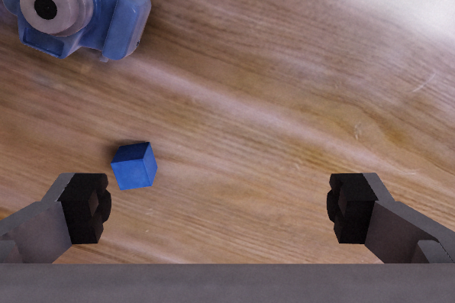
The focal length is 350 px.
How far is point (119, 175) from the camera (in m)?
0.27
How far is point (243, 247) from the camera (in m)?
0.34
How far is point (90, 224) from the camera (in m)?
0.11
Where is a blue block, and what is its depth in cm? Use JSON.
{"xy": [131, 169], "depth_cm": 26.5}
